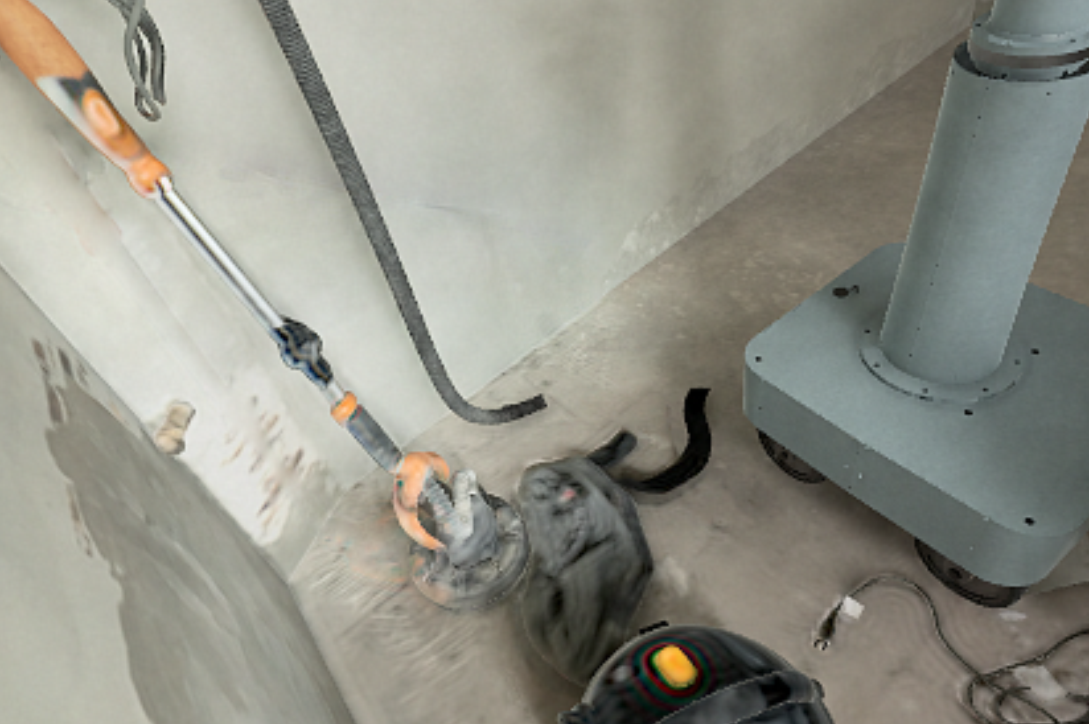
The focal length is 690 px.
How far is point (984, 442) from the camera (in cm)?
104.5
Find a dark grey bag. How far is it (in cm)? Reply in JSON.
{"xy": [572, 598], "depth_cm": 129.7}
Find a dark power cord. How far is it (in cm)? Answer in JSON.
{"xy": [1032, 677], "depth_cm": 110.2}
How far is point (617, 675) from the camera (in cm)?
83.3
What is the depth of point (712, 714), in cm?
73.8
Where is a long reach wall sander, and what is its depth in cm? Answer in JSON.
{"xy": [455, 561], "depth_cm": 136.2}
